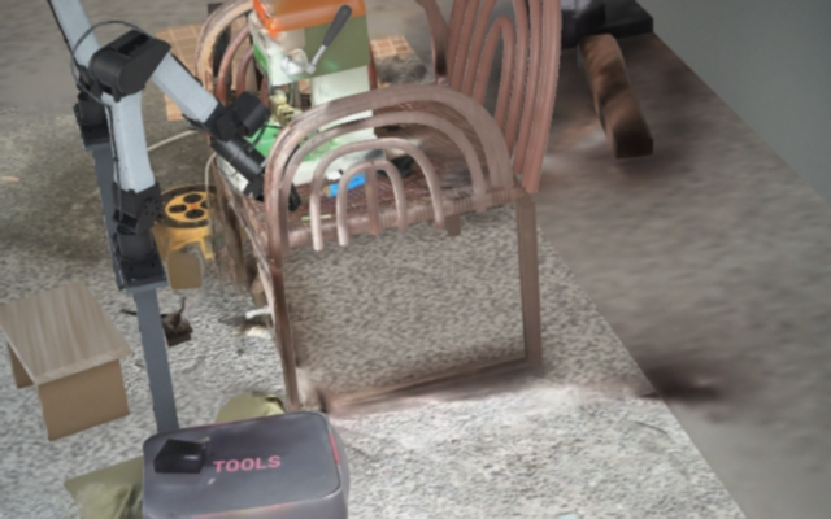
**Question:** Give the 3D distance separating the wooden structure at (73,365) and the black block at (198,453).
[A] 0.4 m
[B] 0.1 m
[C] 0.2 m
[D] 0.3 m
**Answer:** A

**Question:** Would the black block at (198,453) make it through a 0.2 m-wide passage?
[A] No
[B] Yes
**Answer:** B

